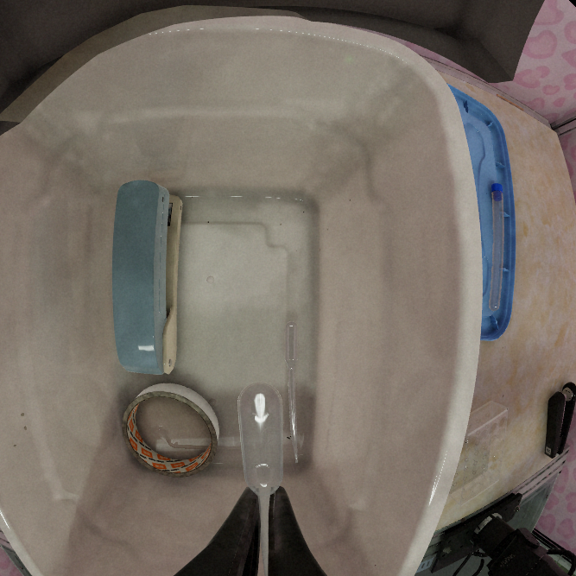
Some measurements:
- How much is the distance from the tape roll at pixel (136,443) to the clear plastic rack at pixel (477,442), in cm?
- 37.8 centimeters
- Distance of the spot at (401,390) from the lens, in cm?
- 12.4 centimeters
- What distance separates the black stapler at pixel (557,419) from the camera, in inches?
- 11.7 inches
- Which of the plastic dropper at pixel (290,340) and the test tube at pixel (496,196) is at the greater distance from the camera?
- the test tube
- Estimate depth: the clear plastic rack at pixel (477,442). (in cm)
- 25.5 centimeters
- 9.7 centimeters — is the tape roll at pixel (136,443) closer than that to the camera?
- no
